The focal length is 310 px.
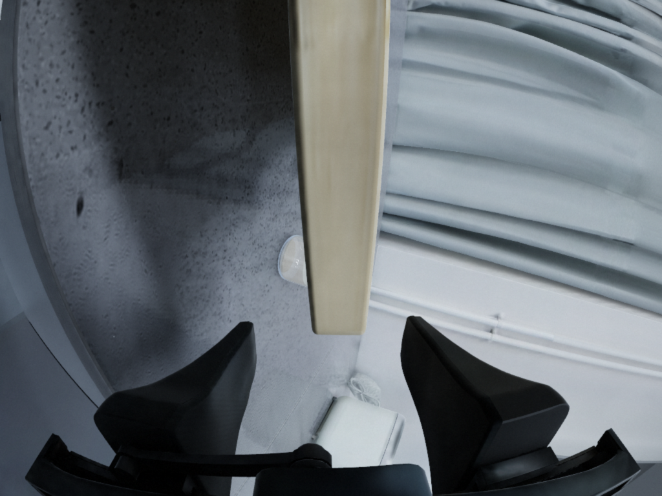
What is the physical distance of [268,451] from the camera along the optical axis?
38.1 centimetres

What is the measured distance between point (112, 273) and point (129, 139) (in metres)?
0.062

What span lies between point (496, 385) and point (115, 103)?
0.543ft

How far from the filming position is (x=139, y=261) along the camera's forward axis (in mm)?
136

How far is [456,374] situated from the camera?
74 millimetres

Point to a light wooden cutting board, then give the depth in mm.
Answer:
(347, 81), 46 mm

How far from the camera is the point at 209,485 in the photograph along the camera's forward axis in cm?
6.1

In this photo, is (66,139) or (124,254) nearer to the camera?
(66,139)

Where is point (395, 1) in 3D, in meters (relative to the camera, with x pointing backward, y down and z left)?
(-0.404, -0.415, -0.108)

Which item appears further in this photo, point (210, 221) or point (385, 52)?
point (210, 221)

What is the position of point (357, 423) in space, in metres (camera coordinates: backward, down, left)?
(-0.651, 0.413, -0.063)

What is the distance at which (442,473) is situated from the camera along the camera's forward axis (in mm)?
72

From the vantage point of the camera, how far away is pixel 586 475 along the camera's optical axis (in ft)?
0.133

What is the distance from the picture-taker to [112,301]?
12.4cm

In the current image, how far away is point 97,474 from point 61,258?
8.5cm

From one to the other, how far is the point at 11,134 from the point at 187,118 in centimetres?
9.0

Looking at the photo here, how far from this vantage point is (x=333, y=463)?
596 millimetres

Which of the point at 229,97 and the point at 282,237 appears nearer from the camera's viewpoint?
the point at 229,97
